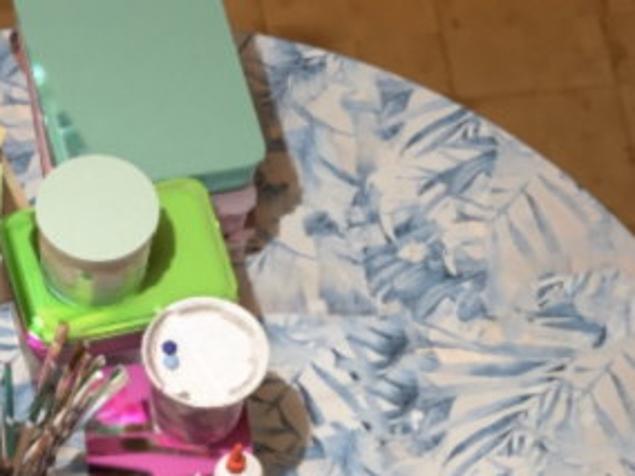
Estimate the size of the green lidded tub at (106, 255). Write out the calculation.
Real span ≈ 13.5 cm
Edges: (96, 154), (96, 306)
Apparent span = 306 − 154 = 152 px
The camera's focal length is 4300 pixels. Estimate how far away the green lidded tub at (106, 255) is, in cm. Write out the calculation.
Depth = focal length × real span / apparent span = 4300 × 13.5 / 152 = 381.9 cm
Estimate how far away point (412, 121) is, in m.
4.151
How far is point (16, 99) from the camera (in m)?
4.155
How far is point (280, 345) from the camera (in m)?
4.033
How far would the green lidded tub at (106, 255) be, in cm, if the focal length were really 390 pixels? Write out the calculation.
Depth = focal length × real span / apparent span = 390 × 13.5 / 152 = 34.6 cm
